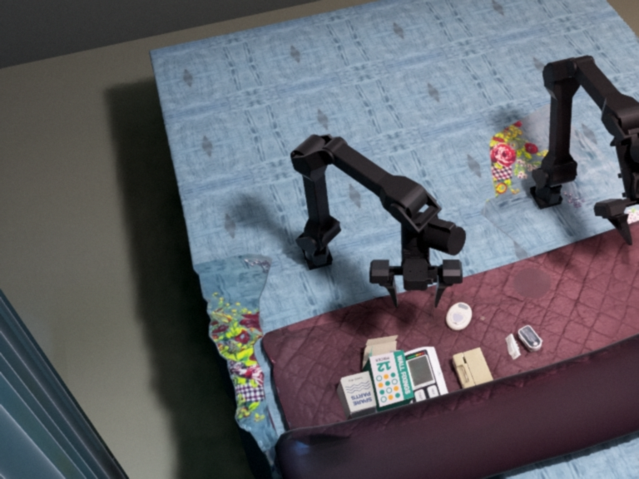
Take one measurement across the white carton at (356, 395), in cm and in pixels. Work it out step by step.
Actual span ≈ 7.5 cm
Endpoints: (340, 400), (373, 391)
Apparent span = √((373 - 340)² + (400 - 391)²) = 34 px
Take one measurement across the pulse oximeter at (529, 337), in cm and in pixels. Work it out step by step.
Actual span ≈ 6.1 cm
Endpoints: (521, 328), (539, 349)
Apparent span = √((539 - 521)² + (349 - 328)²) = 28 px
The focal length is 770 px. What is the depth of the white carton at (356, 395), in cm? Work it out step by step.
Depth = focal length · actual span / apparent span = 770 · 7.5 / 34 = 169.9 cm
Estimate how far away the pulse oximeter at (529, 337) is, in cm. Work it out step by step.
Depth = focal length · actual span / apparent span = 770 · 6.1 / 28 = 167.8 cm
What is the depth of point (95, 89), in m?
3.09
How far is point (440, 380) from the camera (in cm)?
165.5
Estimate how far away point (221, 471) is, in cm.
212.3
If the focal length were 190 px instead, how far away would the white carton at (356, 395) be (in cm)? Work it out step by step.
Depth = focal length · actual span / apparent span = 190 · 7.5 / 34 = 41.9 cm
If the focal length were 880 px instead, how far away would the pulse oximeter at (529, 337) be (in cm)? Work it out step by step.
Depth = focal length · actual span / apparent span = 880 · 6.1 / 28 = 191.7 cm
